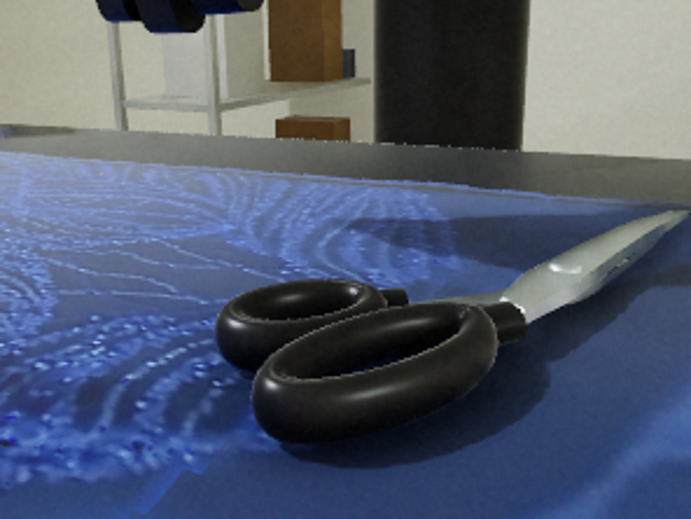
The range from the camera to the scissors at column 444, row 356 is 169 mm.
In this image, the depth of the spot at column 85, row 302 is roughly 239 mm.
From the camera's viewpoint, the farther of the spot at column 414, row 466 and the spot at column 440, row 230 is the spot at column 440, row 230.
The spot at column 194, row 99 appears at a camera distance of 2350 mm.
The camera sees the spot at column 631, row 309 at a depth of 234 mm.
